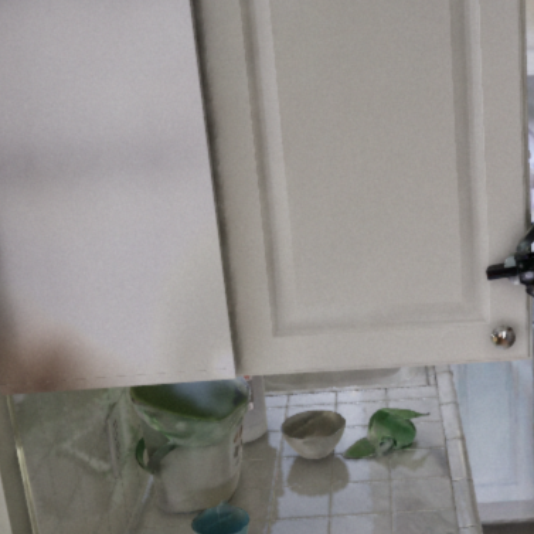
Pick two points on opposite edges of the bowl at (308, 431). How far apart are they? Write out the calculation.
Actual size ≈ 11.9 cm
Edges: (281, 434), (342, 434)
Size in pixels = 342 - 281 = 61 px
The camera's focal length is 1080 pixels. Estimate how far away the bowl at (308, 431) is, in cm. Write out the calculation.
Depth = focal length × actual size / size in pixels = 1080 × 11.9 / 61 = 210.7 cm
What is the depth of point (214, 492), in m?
1.95
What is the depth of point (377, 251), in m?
1.32
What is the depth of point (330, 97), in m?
1.26
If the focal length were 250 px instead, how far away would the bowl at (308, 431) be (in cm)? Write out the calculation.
Depth = focal length × actual size / size in pixels = 250 × 11.9 / 61 = 48.8 cm
